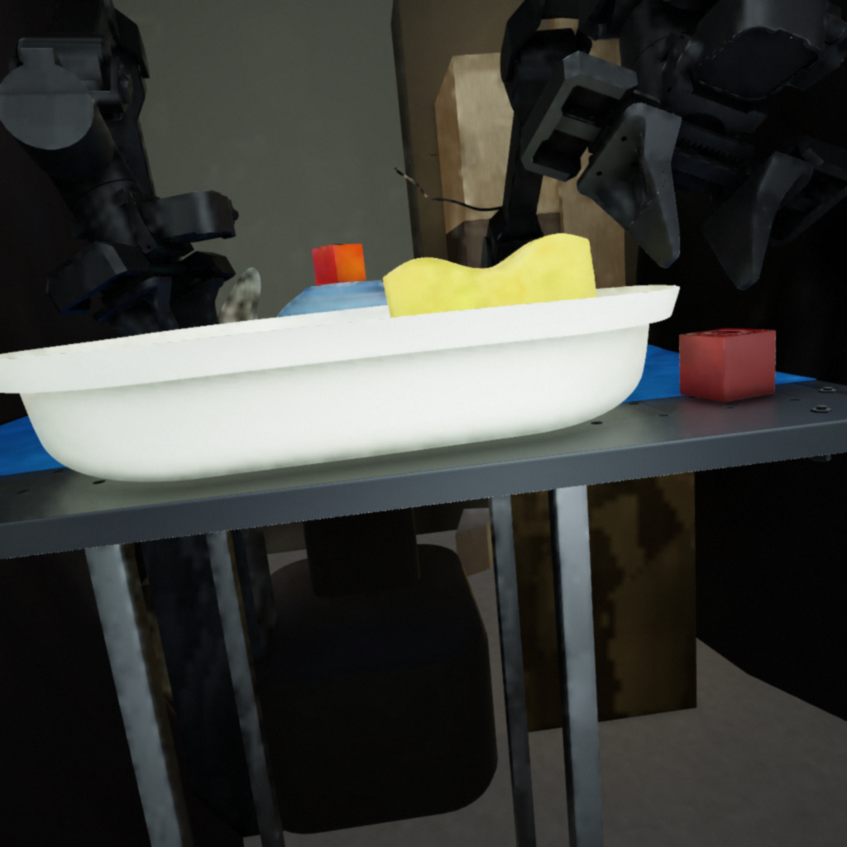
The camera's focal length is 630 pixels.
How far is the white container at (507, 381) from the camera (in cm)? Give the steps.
Actual size ≈ 23.5 cm
Opposite edges: (31, 424), (646, 345)
Size in pixels = √((646 - 31)² + (424 - 345)²) = 620 px
Depth = focal length × actual size / size in pixels = 630 × 23.5 / 620 = 23.9 cm
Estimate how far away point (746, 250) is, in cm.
33.3
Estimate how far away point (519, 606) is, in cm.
110.6
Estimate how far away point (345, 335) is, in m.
0.21
